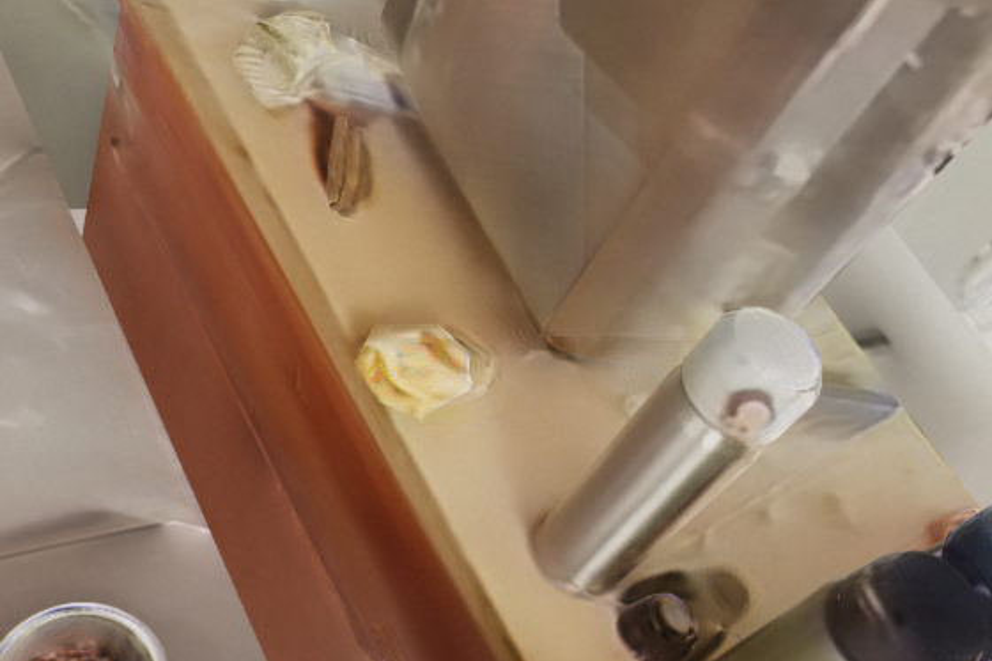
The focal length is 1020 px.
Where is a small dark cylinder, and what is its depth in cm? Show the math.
Pixel: (674, 626)
Opposite edges: (621, 653), (696, 616)
Size in pixels = √((696 - 621)² + (653 - 616)²) = 84 px
Actual size ≈ 5.3 cm
Depth = focal length × actual size / size in pixels = 1020 × 5.3 / 84 = 64.4 cm
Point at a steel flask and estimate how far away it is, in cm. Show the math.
Pixel: (674, 475)
Opposite edges: (639, 409), (720, 490)
Size in pixels = √((720 - 639)² + (490 - 409)²) = 115 px
Actual size ≈ 6.4 cm
Depth = focal length × actual size / size in pixels = 1020 × 6.4 / 115 = 56.8 cm
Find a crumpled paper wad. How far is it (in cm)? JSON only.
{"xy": [404, 357], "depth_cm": 66.1}
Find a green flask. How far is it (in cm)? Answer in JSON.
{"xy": [932, 624], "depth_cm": 50.7}
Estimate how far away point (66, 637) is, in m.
0.53
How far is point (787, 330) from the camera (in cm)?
53.0
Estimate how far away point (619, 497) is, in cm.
58.7
